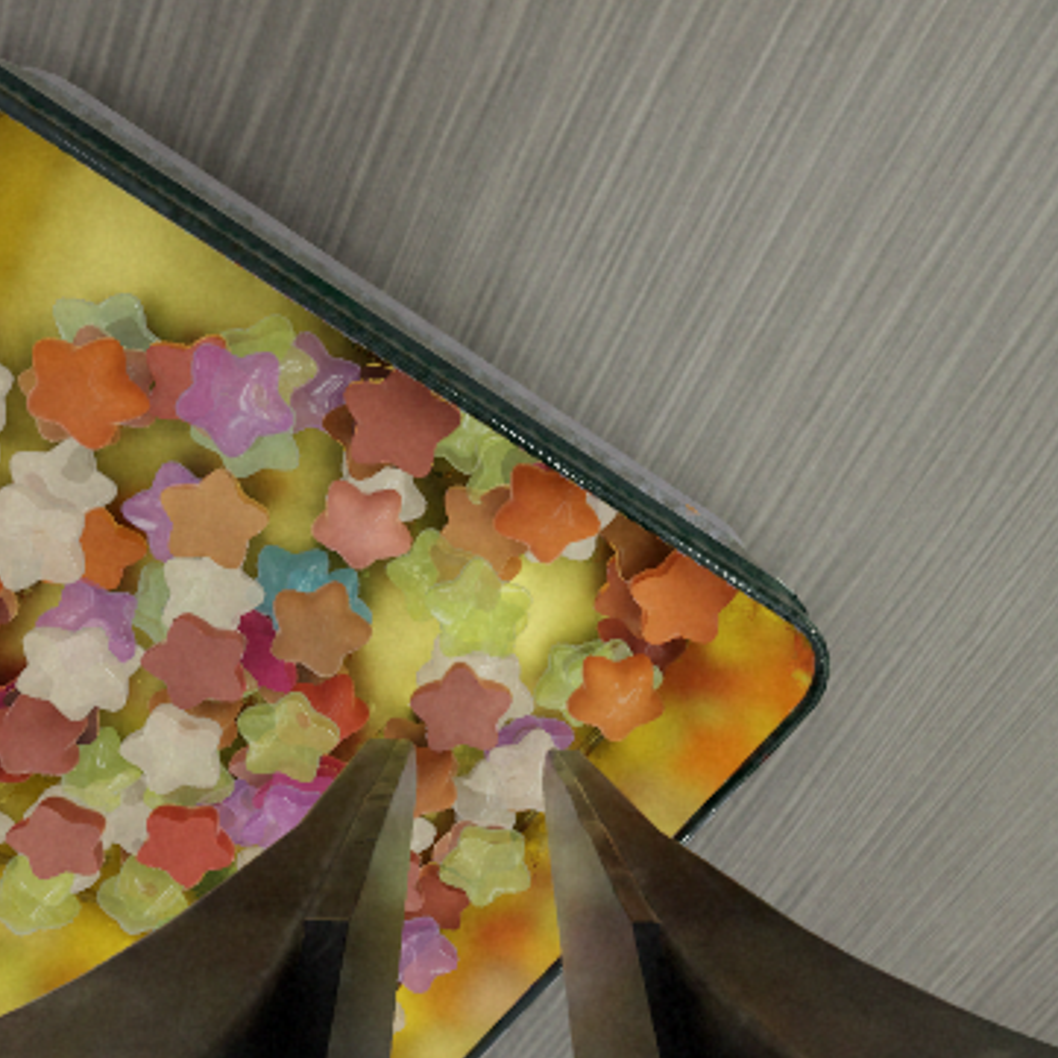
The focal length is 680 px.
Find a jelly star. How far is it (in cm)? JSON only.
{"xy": [470, 713], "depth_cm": 13.6}
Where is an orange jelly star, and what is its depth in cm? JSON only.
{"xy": [599, 698], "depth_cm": 13.7}
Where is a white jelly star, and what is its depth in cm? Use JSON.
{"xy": [16, 537], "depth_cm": 12.2}
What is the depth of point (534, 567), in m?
0.147
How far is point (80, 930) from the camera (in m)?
0.168
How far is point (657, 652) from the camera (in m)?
0.146
